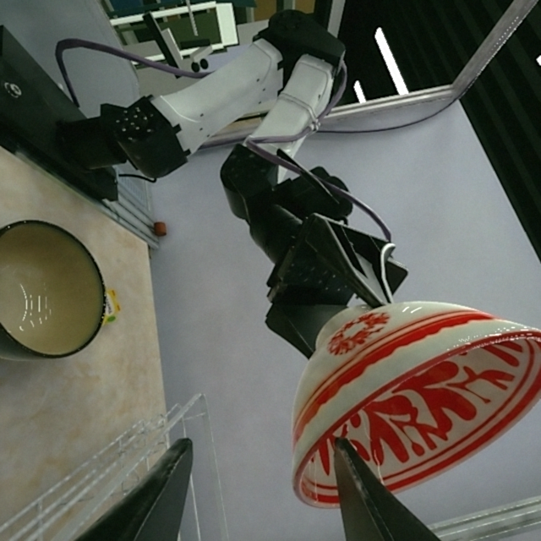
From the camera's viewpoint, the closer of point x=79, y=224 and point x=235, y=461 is point x=79, y=224.
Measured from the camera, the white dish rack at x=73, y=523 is 14.1 cm away.
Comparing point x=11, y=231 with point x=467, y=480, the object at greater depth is point x=467, y=480.
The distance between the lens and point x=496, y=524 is 47.3 cm.
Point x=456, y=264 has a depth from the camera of 62.5 cm.
